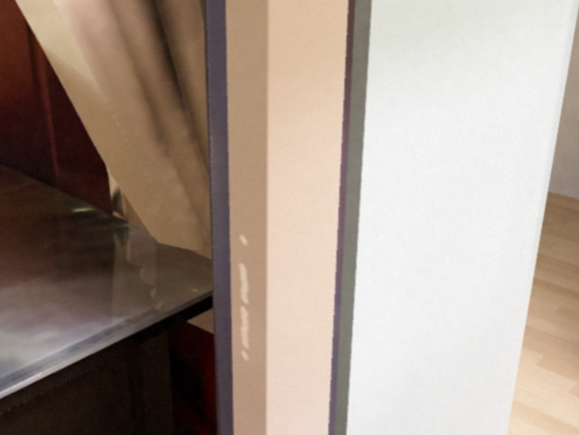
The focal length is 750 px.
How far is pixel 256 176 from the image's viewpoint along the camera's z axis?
0.396 m

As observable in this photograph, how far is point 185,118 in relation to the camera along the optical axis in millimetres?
535

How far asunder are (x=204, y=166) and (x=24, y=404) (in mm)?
225

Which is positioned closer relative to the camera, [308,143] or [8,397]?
[308,143]

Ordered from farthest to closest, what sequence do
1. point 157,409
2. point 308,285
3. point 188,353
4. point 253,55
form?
1. point 188,353
2. point 157,409
3. point 308,285
4. point 253,55

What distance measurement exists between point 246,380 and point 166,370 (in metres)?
0.205

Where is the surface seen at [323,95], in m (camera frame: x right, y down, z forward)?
(0.019, -0.066, 0.408)

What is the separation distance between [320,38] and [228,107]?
0.060 metres

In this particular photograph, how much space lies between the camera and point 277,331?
0.436 metres

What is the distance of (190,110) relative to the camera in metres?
0.547

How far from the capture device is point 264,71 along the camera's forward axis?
1.215ft

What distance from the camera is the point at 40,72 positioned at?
882 mm

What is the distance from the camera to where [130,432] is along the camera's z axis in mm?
657

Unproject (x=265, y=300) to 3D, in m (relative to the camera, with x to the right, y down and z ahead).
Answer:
(-0.014, 0.047, 0.421)

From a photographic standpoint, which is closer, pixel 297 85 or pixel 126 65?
pixel 297 85

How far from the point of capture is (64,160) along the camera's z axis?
3.024 ft

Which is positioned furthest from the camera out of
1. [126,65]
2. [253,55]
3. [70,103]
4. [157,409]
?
[70,103]

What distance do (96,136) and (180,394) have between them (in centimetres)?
59.2

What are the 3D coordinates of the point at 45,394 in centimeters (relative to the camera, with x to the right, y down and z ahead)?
(-18.8, 13.6, 57.2)

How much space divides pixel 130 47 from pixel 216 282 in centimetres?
16.6

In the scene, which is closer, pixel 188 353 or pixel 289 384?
pixel 289 384

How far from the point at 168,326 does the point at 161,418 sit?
114mm

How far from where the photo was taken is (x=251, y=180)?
0.400 metres
